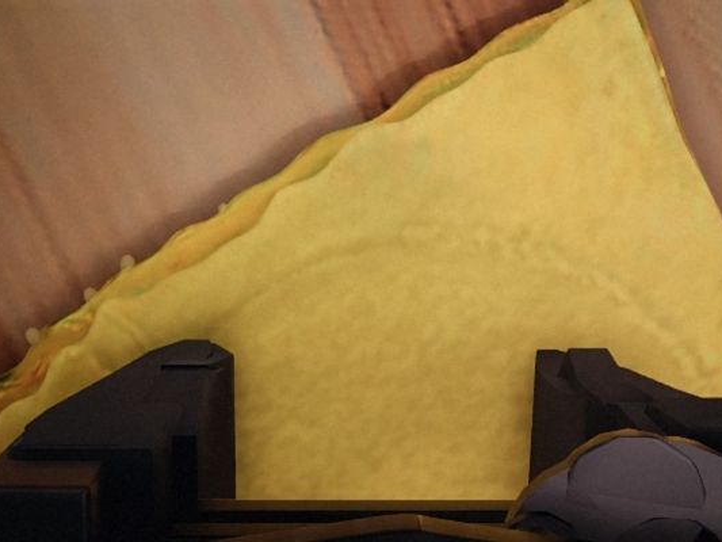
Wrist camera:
the spot at pixel (92,163) camera depth: 14.4 cm.
distance from camera to the spot at pixel (340,451): 14.3 cm.
the spot at pixel (405,110) depth value: 13.4 cm.
the spot at pixel (319,453) distance from lens: 14.3 cm.
